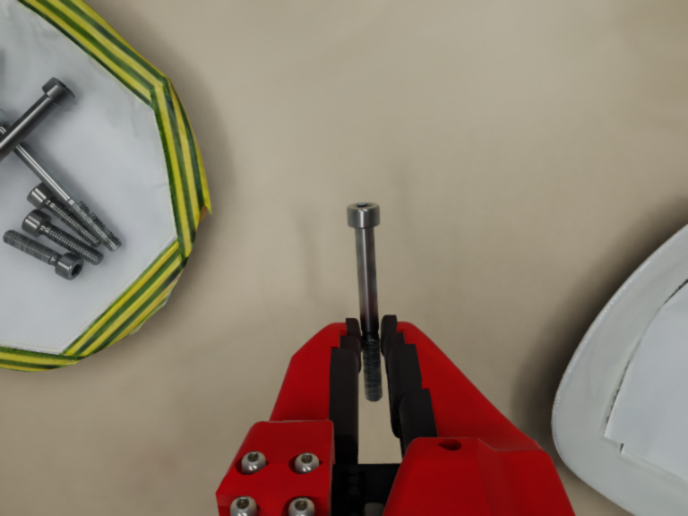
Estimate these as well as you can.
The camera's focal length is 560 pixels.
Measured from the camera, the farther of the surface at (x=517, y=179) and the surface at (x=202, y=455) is the surface at (x=202, y=455).
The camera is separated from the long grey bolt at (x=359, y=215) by 6.4 inches.
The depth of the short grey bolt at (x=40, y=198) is 8.3 inches.
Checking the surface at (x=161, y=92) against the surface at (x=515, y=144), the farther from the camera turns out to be the surface at (x=515, y=144).
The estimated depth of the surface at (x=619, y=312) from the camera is 8.7 inches.
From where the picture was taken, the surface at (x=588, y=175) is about 9.0 inches away.
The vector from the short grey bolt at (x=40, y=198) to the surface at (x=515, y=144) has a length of 7.4 inches.
